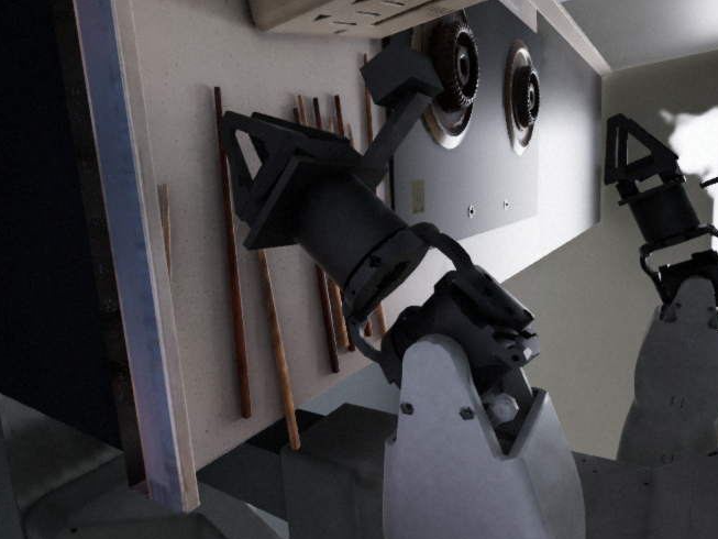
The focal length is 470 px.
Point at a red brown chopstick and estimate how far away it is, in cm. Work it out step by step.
Position in the image: (238, 341)
Edges: (216, 87), (246, 418)
Size in the image = √((246 − 216)² + (418 − 87)²) = 332 px
True size ≈ 26.2 cm
Depth = focal length × true size / size in the image = 470 × 26.2 / 332 = 37.1 cm
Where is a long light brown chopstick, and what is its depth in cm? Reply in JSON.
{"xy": [294, 440], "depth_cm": 44.2}
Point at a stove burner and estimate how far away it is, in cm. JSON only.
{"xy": [518, 54], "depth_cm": 94.2}
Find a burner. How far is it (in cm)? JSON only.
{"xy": [465, 64], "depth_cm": 67.2}
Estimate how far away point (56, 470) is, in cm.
88.2
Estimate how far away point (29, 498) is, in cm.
84.6
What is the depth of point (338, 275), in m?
0.281
